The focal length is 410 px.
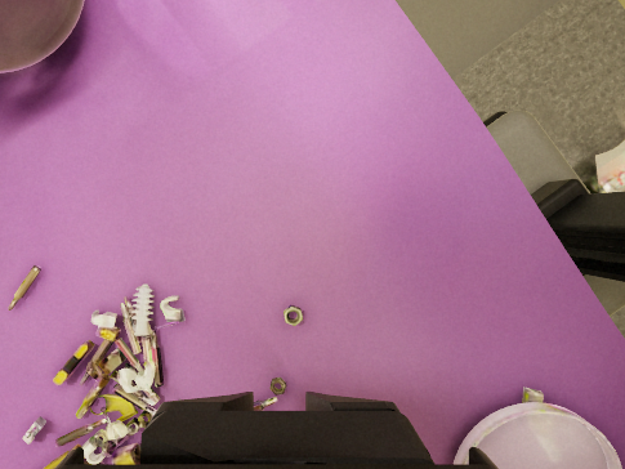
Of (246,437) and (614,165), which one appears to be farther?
(614,165)

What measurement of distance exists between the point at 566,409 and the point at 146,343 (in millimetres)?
236

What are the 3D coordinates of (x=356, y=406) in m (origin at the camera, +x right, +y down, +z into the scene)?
(0.012, 0.047, 0.118)

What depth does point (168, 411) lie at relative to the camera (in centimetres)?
11.1

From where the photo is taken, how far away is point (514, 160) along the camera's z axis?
0.88m

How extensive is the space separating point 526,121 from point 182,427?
0.95 m

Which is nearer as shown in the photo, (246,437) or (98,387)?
(246,437)

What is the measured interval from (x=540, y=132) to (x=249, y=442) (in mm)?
955

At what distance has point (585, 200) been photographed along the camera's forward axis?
764mm

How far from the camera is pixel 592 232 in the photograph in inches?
26.41

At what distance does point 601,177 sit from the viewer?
3.496 feet

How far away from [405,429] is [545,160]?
36.28 inches

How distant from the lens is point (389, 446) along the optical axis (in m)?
0.10

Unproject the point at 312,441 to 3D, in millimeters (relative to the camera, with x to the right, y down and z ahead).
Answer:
(0, 51, 104)

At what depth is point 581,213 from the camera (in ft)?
2.39

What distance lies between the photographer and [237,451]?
0.333ft
